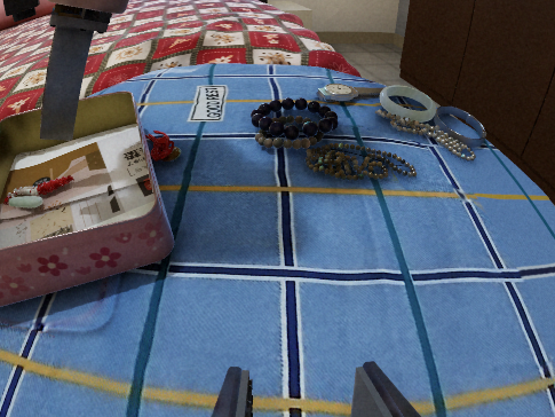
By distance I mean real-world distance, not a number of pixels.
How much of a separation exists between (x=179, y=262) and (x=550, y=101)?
1.576m

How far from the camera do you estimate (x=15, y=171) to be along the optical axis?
0.861 ft

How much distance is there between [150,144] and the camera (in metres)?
0.310

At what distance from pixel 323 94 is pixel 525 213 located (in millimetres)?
256

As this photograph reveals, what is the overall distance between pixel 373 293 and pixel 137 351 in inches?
5.57

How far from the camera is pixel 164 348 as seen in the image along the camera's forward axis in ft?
0.540

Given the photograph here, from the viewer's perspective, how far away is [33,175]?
263 millimetres

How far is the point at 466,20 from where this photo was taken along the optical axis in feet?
4.462

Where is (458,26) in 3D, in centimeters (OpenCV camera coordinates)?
(98.8, -96.4, 143.2)

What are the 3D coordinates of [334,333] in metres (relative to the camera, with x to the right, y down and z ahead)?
(0.032, 0.070, 0.175)

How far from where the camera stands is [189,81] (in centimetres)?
42.9

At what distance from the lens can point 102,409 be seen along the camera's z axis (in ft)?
0.441

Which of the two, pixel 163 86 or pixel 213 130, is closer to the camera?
pixel 213 130

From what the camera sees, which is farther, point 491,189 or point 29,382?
point 491,189

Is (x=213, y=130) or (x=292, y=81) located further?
(x=292, y=81)

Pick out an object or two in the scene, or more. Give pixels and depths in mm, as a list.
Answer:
- pearl necklace [437,133]: 322 mm
- silver metal bangle [480,128]: 339 mm
- silver wristwatch [374,93]: 390 mm
- pink metal tin box [112,244]: 179 mm
- brown bead necklace [327,156]: 282 mm
- dark purple bead bracelet [256,116]: 313 mm

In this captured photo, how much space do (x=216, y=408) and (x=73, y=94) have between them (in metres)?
0.218

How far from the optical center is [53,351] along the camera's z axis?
0.504 ft
